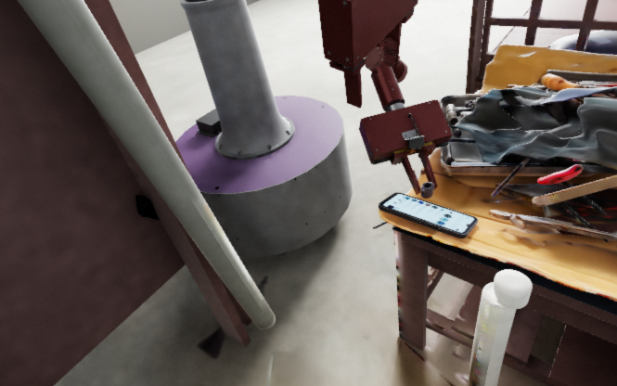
Query: depth of the dark crumpled cloth near x=609, y=135
In cm, please. Round it. Number only.
Result: 63
Query: depth of the grey cloth sheet near x=563, y=94
In cm, please. Round it. Number only.
Result: 75
Query: depth of the black smartphone near x=405, y=208
In cm, please. Round it. Number only.
Result: 68
Query: depth of the surface at x=59, y=107
In cm, please. Round it. Number only.
Result: 60
Query: depth of the surface at x=298, y=70
In cm, please. Round it. Number only.
Result: 244
Query: depth of the surface at x=370, y=30
In cm, please. Round it. Number only.
Result: 45
Query: What is the distance between the camera and the surface at x=54, y=372? In cm, please. Round it. Number only.
Result: 71
Query: Tell me how far into the scene the surface at x=203, y=93 sits, measured from the camera. In cm, please. Round it. Number only.
Result: 242
